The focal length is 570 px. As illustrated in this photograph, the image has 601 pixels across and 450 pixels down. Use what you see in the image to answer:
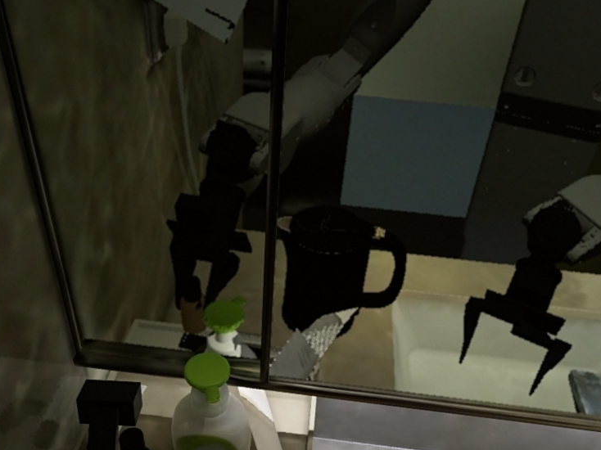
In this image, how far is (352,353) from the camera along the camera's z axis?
549 mm

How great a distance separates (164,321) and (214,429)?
0.119 m

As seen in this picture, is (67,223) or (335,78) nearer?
(335,78)

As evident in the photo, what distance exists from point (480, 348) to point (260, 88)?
31.4 centimetres

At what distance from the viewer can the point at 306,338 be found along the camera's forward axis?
544 millimetres

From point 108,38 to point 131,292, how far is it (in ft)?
0.804

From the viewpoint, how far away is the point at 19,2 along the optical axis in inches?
15.56

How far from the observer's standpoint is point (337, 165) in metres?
0.434

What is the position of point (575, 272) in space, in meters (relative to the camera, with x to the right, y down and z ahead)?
(0.226, 0.039, 0.469)

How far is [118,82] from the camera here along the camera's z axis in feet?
1.386

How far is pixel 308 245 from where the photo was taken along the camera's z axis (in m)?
0.480

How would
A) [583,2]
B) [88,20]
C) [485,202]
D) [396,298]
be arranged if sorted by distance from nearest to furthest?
[583,2] → [88,20] → [485,202] → [396,298]

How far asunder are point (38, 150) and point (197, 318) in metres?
0.213

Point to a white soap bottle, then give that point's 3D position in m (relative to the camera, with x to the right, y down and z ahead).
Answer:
(192, 429), at (-0.108, 0.204, 0.561)

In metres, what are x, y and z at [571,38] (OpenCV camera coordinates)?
(0.173, -0.119, 0.366)

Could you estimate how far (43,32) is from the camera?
0.406m

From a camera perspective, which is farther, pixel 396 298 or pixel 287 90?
pixel 396 298

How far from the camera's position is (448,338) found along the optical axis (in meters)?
0.526
